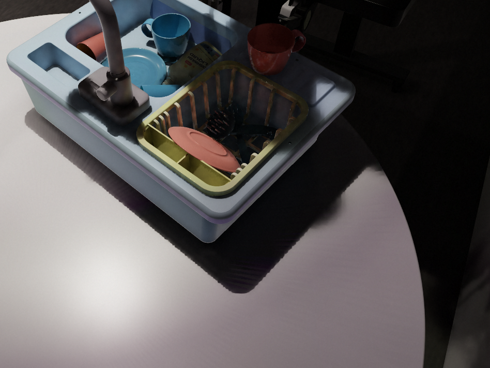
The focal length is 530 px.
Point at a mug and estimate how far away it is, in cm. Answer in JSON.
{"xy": [266, 58], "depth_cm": 63.7}
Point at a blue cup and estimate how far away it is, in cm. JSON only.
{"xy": [166, 27], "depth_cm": 79.8}
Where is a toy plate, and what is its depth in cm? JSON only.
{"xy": [229, 163], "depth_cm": 60.9}
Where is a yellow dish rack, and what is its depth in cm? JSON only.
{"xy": [182, 159], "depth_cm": 59.3}
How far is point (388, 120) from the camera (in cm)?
214.7
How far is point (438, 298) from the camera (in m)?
1.690
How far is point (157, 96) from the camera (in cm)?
69.5
